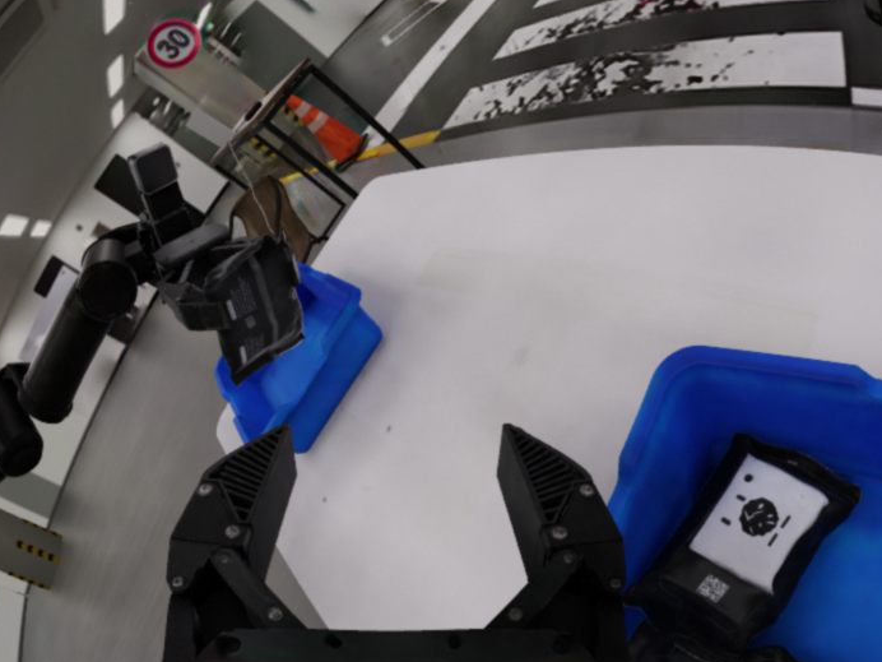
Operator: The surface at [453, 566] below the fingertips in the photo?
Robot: yes
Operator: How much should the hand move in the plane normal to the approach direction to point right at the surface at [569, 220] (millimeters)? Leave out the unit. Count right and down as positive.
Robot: +177, -66
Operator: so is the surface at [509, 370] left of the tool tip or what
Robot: no
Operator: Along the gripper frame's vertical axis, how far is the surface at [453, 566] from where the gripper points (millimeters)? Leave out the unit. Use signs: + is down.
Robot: +186
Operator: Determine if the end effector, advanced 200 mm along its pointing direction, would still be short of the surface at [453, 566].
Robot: no
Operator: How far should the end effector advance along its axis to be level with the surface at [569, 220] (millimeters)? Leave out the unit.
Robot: 298
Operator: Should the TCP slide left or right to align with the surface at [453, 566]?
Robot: right
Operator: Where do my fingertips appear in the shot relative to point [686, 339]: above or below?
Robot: below
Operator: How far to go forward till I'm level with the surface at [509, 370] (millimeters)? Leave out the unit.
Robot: 206
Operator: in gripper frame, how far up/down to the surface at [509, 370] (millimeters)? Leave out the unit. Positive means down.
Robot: +63
